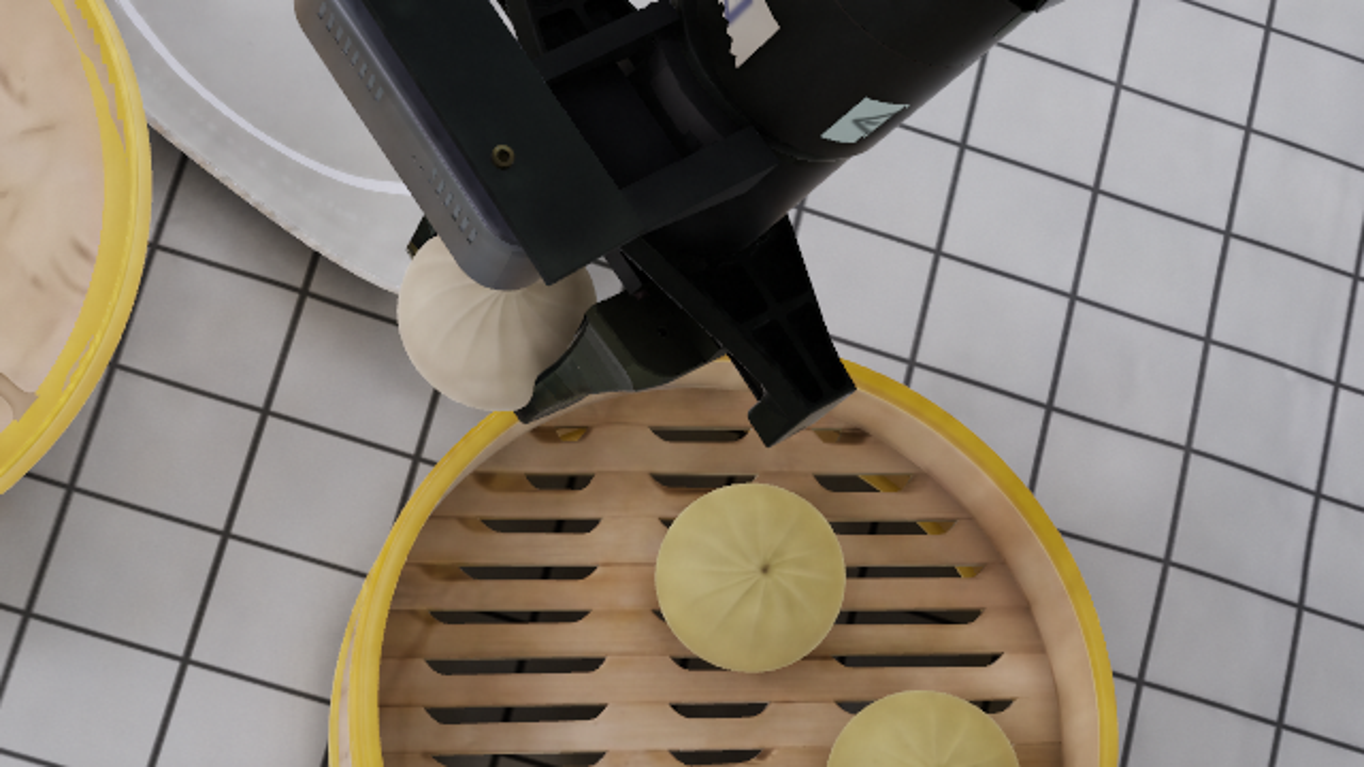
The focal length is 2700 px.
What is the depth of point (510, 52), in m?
0.59
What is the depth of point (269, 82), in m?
0.84
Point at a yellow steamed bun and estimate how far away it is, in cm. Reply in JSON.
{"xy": [764, 569], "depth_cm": 76.3}
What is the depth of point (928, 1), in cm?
56.7
